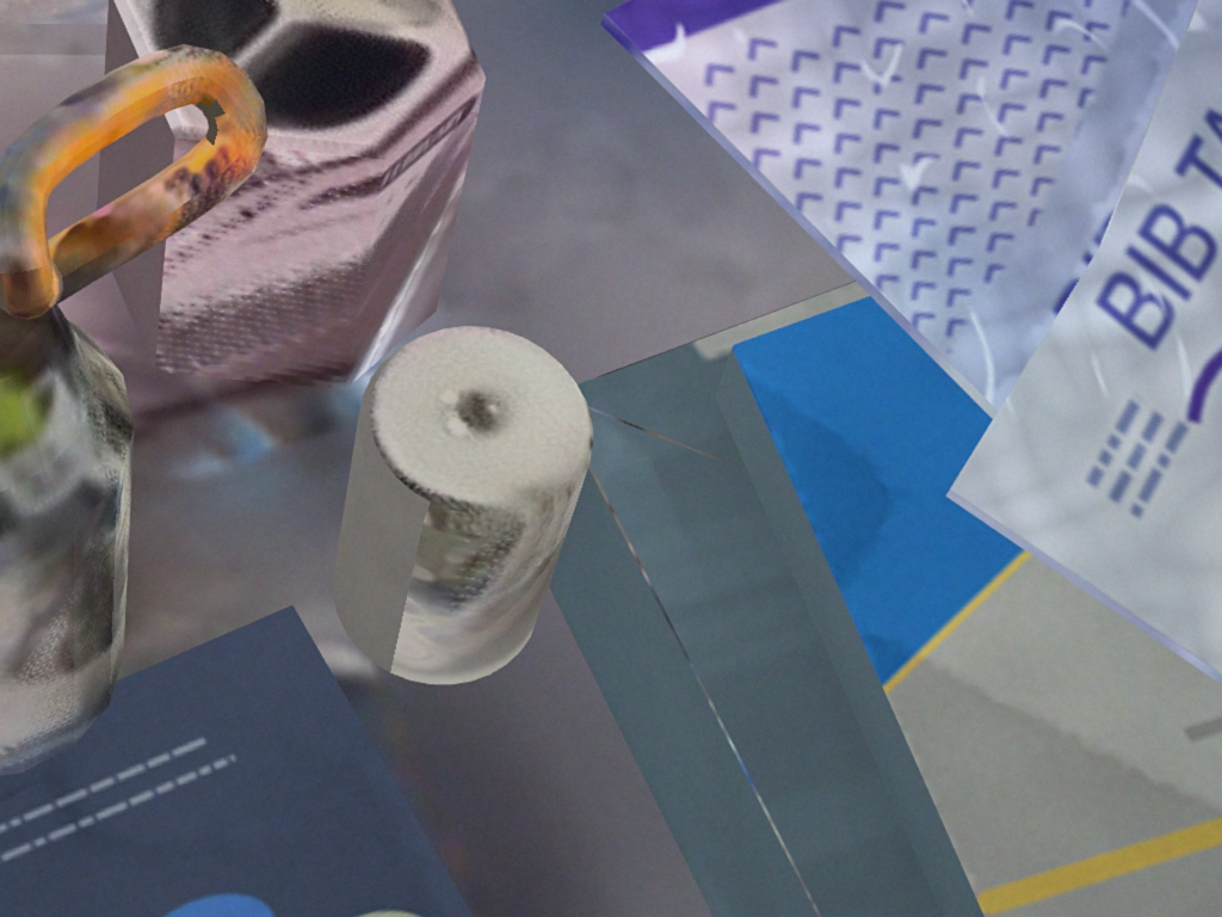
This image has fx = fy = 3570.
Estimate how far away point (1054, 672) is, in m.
0.760
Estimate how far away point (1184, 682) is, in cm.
76.4
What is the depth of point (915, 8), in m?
0.810
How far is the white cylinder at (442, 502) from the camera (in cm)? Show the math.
Actual size: about 4.9 cm
Endpoints: (348, 483), (567, 527)
Apparent size = sqrt((567 - 348)^2 + (527 - 483)^2) = 223 px
Depth = focal length * actual size / apparent size = 3570 * 4.9 / 223 = 78.4 cm
